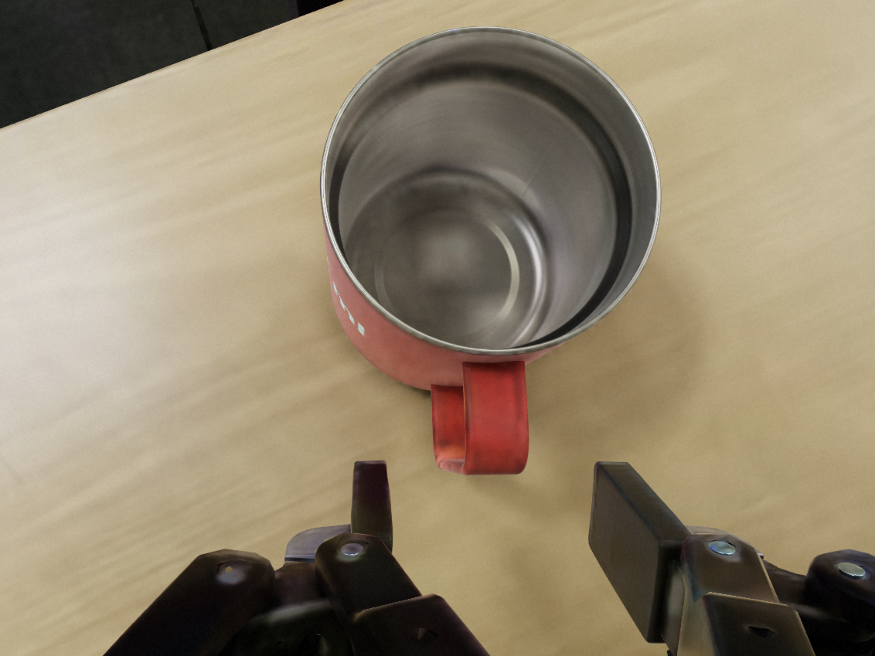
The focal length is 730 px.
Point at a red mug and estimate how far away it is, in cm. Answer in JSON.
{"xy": [427, 235], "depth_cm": 26.5}
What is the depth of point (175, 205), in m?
0.274
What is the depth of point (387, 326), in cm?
18.3
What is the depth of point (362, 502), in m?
0.143
